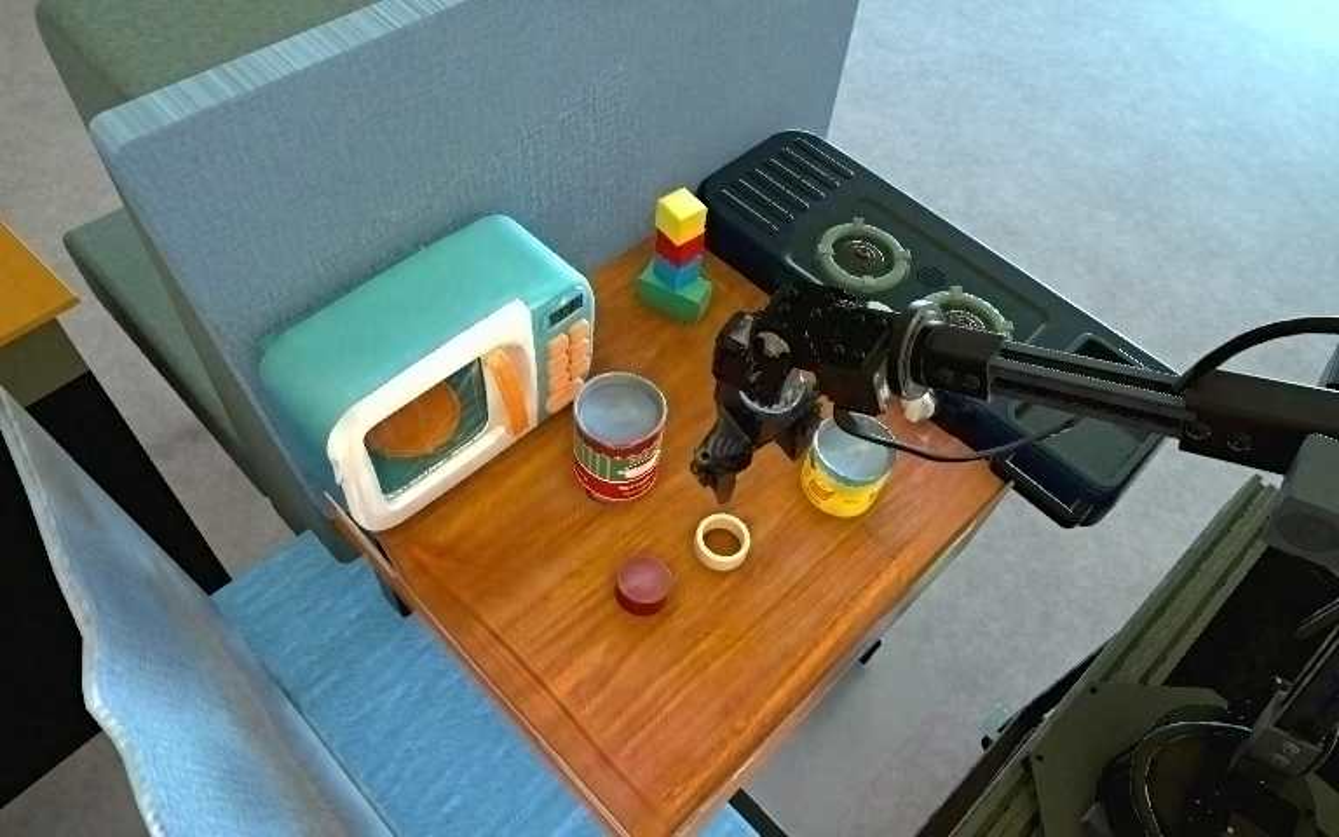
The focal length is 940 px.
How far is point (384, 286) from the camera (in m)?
0.650
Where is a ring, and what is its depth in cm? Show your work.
Position in the image: (712, 560)
Opposite edges: (693, 542), (749, 542)
Apparent size = 749 - 693 = 56 px
Actual size ≈ 4.2 cm
Distance = focal length * actual size / apparent size = 940 * 4.2 / 56 = 70.5 cm
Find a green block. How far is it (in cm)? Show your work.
Position in the image: (682, 302)
Opposite edges: (639, 277), (707, 305)
Apparent size = sqrt((707 - 639)^2 + (305 - 277)^2) = 74 px
Actual size ≈ 6.7 cm
Distance = focal length * actual size / apparent size = 940 * 6.7 / 74 = 85.1 cm
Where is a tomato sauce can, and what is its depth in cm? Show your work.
Position in the image: (605, 421)
Opposite edges: (619, 373), (619, 500)
Apparent size = 500 - 373 = 127 px
Actual size ≈ 10.1 cm
Distance = focal length * actual size / apparent size = 940 * 10.1 / 127 = 74.8 cm
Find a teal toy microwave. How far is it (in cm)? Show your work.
Position in the image: (431, 342)
Opposite edges: (294, 451), (585, 280)
Apparent size = sqrt((585 - 294)^2 + (451 - 280)^2) = 338 px
Actual size ≈ 23.8 cm
Distance = focal length * actual size / apparent size = 940 * 23.8 / 338 = 66.2 cm
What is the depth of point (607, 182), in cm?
80.9
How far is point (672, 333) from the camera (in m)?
0.846
